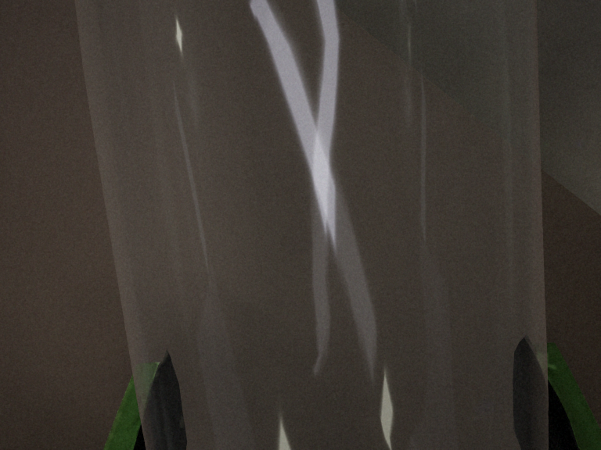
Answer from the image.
1. How far do you reckon point (588, 28) is from point (107, 300)? [cm]
It comes to 99.3 centimetres.
2. Need depth of point (64, 307) from the camera. [cm]
About 20.2 centimetres.
3. Does point (28, 71) lie beyond 40 centimetres of the camera?
nope
4. Depth estimate for point (575, 65), please. [cm]
About 103.4 centimetres.
5. Please report the distance between the lens and point (30, 203). [cm]
That's 19.5 centimetres.
6. Report the depth value at point (588, 28). [cm]
About 102.1 centimetres from the camera.
7. Can you see whether point (107, 300) or point (588, 179) is farther from the camera?
Looks like point (588, 179).
